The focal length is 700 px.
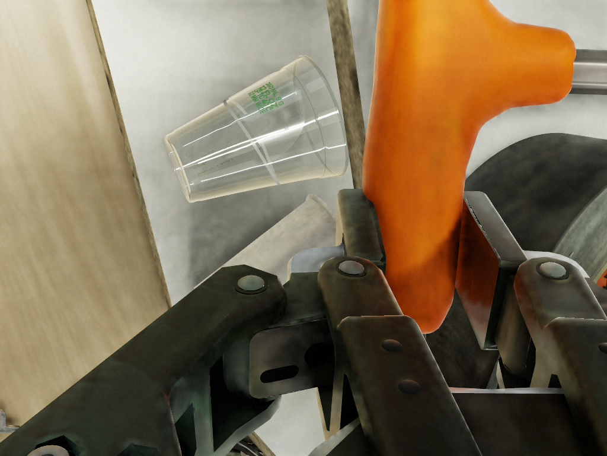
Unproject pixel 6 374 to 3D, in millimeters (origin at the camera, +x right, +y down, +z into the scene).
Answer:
(-210, 103, 492)

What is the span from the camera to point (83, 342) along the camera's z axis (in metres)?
0.515

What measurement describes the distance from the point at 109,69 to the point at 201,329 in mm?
389

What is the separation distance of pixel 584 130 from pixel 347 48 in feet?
0.361

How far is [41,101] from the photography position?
46.0 cm

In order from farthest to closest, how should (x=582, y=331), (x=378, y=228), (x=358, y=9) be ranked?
(x=358, y=9)
(x=378, y=228)
(x=582, y=331)

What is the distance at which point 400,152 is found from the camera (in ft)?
0.501

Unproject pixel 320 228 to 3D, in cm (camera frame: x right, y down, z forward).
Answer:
(1.2, 0.1, 49.3)

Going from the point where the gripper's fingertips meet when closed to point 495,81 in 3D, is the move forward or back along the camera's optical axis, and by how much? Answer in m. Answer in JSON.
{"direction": "back", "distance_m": 0.023}

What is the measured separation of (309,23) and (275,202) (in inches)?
5.45

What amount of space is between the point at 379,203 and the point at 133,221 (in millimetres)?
382

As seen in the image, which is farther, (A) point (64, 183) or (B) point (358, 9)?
(A) point (64, 183)

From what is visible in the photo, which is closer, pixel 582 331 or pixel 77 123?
pixel 582 331

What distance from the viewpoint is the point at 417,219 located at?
0.155 m

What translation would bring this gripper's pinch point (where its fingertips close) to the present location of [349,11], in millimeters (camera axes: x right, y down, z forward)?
(-13, -62, 28)

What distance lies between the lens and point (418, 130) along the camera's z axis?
0.151 meters

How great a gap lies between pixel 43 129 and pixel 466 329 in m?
0.353

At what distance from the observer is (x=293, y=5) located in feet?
1.691

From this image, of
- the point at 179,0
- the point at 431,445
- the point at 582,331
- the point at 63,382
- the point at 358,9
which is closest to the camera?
the point at 431,445

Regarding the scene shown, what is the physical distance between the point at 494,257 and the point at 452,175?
24 millimetres

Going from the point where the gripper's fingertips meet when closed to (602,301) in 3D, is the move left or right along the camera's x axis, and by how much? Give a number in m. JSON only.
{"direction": "right", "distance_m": 0.030}

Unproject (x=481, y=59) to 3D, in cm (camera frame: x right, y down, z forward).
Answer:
(3.8, -3.6, 14.9)

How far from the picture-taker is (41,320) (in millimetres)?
495

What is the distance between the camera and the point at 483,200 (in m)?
0.162

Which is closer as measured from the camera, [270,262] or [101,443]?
[101,443]

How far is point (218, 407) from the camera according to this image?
0.126 metres

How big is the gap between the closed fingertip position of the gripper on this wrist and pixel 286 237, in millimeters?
326
